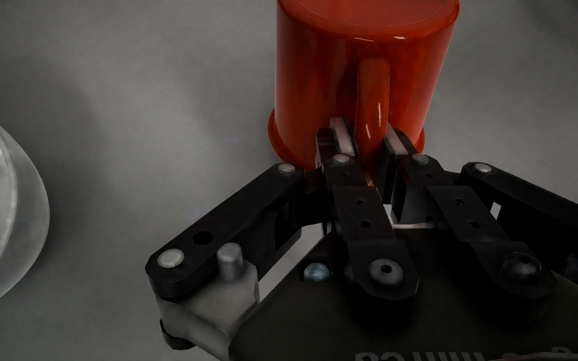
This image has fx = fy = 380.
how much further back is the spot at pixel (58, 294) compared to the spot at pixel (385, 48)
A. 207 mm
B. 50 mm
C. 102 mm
C
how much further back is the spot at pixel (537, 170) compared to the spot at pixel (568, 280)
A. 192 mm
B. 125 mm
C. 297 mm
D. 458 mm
A
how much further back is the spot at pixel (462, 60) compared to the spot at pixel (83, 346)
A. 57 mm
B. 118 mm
A
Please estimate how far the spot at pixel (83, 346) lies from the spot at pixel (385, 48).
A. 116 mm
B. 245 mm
B
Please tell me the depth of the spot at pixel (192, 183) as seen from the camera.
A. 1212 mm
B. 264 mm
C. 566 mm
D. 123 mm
B
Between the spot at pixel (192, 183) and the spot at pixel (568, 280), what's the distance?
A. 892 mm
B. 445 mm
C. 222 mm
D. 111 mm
C
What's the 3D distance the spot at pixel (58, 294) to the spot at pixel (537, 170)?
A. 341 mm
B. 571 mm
A
